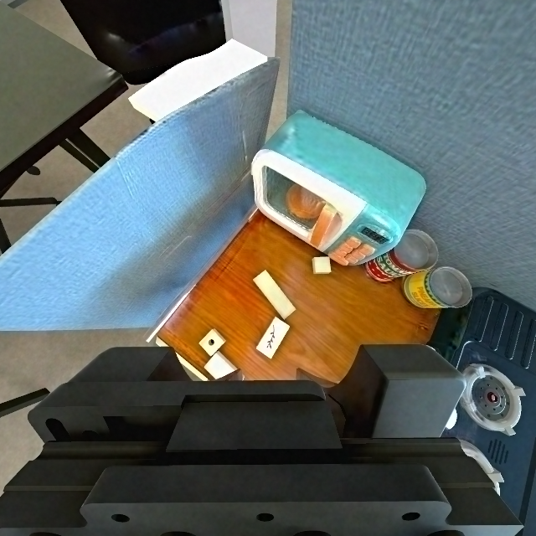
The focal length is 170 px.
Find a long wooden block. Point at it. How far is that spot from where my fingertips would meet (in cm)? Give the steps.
Where the fingertips would meet: pixel (269, 373), depth ≈ 14.5 cm
Long wooden block: pixel (278, 296), depth ≈ 31.6 cm
Ahead = object depth − fingertip depth = 31.6 − 14.5 = 17.1 cm
Right of the fingertips ≈ 1.8 cm
Down from the fingertips ≈ -3.5 cm
Distance = √(ahead² + right² + down²) = √(17.1² + 1.8² + (-3.5)²) = 17.5 cm
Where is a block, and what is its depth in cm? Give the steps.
Location: (277, 332)
Opposite edges: (263, 353), (282, 321)
Apparent size = √((282 − 263)² + (353 − 321)²) = 37 px
Physical size ≈ 6.0 cm
Distance = focal length × physical size / apparent size = 170 × 6.0 / 37 = 27.6 cm
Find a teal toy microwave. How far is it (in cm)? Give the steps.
Location: (344, 174)
Opposite edges: (261, 148), (403, 232)
Apparent size = √((403 − 261)² + (232 − 148)²) = 165 px
Physical size ≈ 20.0 cm
Distance = focal length × physical size / apparent size = 170 × 20.0 / 165 = 20.6 cm
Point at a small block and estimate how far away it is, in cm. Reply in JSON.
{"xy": [213, 335], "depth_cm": 29.4}
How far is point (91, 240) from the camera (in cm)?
28.9
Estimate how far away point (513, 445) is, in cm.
24.3
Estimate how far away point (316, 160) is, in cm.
21.3
